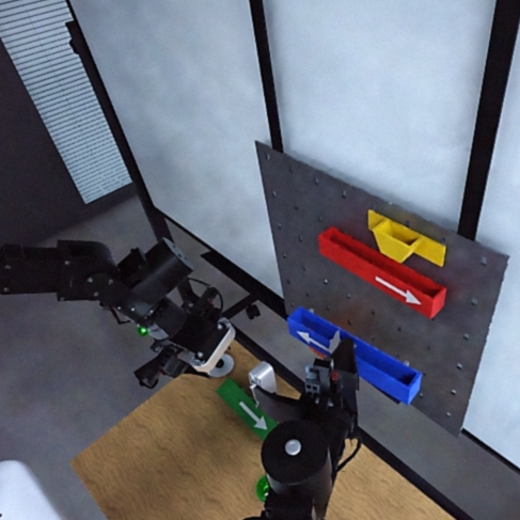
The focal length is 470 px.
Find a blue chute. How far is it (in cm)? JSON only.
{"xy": [408, 385], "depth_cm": 54.4}
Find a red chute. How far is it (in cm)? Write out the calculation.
Pixel: (345, 246)
Endpoints: (321, 232), (443, 305)
Apparent span = √((443 - 321)² + (305 - 232)²) = 142 px
True span ≈ 19.6 cm
Distance from the camera = focal length × true span / apparent span = 470 × 19.6 / 142 = 64.9 cm
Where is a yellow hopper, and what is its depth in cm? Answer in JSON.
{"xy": [390, 242], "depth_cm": 54.7}
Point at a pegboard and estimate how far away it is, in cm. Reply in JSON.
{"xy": [336, 211], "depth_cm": 64.0}
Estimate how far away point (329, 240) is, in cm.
64.1
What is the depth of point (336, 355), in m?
0.575
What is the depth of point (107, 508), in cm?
71.2
